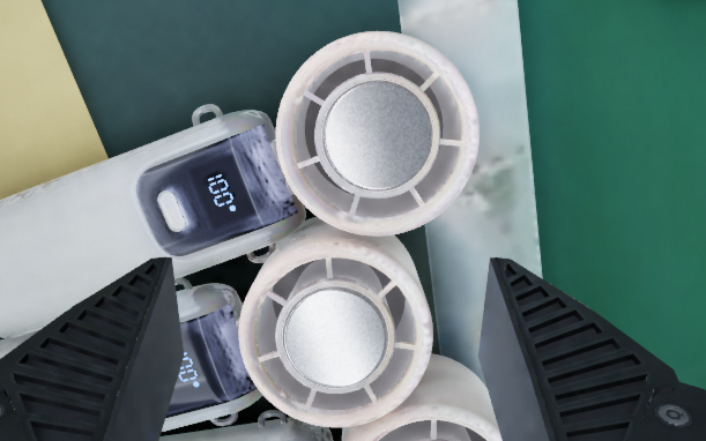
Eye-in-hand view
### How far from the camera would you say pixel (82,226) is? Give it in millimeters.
It's roughly 233 mm from the lens.

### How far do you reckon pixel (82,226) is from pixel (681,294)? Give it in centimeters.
~20.9 cm

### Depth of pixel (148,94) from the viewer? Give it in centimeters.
Estimated at 26.1 cm.

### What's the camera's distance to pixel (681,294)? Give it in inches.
That's 11.3 in.

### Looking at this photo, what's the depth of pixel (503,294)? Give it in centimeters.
About 15.6 cm from the camera.

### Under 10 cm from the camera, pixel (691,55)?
No

